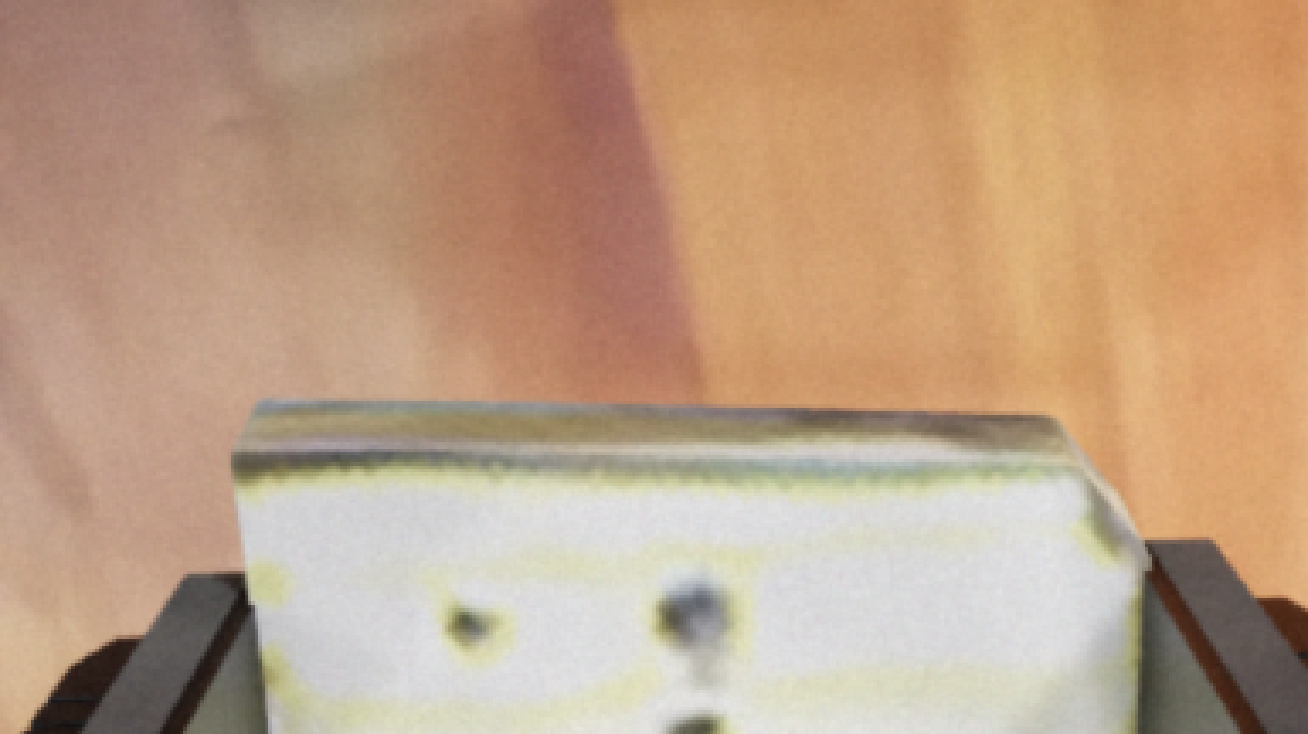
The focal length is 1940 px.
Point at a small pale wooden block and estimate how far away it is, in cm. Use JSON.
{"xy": [918, 722], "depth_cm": 14.5}
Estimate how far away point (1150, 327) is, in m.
0.214
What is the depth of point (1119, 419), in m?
0.217
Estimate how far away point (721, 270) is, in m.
0.211
